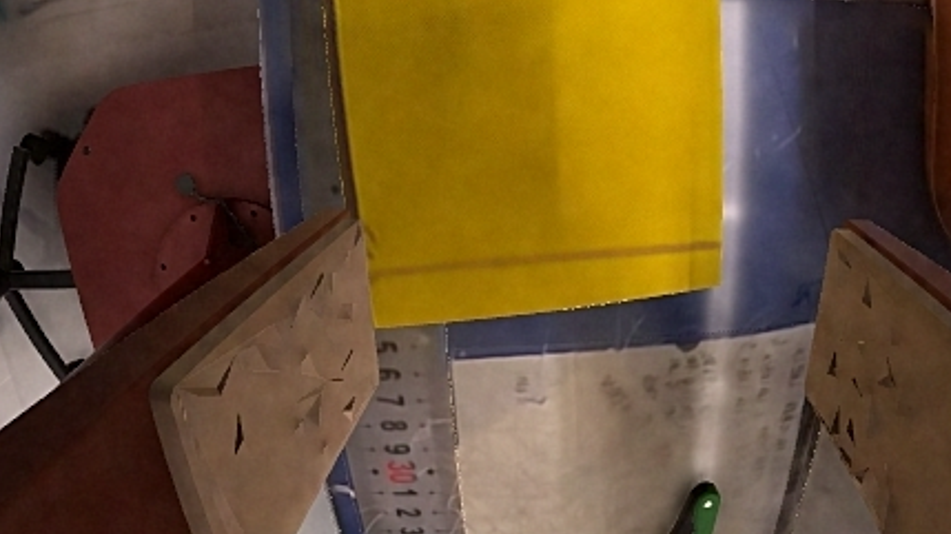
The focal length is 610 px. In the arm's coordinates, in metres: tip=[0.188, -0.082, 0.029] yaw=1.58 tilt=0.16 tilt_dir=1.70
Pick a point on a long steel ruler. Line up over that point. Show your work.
Long steel ruler: at (413, 524)
Where the gripper would land: (547, 195)
Offset right in the image: about -0.044 m
Offset up in the image: about -0.133 m
Image right, in the arm's axes = (cos(yaw), sin(yaw)) = (cos(1.58), sin(1.58)) = (-0.009, 1.000)
Image up, in the arm's axes = (-sin(yaw), cos(yaw)) = (-1.000, -0.009)
Move = offset right * image right + offset up * image up = -0.044 * (-0.009, 1.000) + (-0.133) * (-1.000, -0.009) = (0.133, -0.043) m
New position = tip + move = (0.188, -0.082) + (0.133, -0.043) = (0.321, -0.125) m
Distance to move = sqrt(0.133^2 + (-0.043)^2) = 0.140 m
Lined up already (within 0.02 m)? 0.140 >= 0.02, so no
